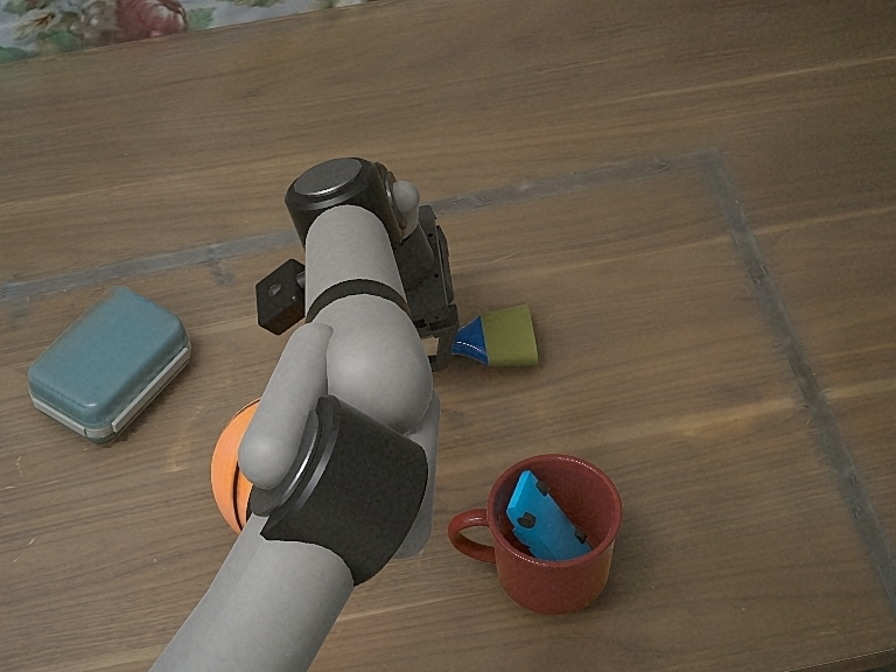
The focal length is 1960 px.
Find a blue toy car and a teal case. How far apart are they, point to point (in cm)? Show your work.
Blue toy car: at (530, 506), depth ≈ 135.0 cm
Teal case: at (78, 373), depth ≈ 146.9 cm
Difference across the image ≈ 34.5 cm
Depth difference = 146.9 - 135.0 = 11.9 cm
Total distance = √(difference across the image² + depth difference²) = √(34.5² + 11.9²) = 36.5 cm
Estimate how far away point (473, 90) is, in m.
1.717
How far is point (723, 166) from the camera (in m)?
1.652
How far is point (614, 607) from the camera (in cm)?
138.8
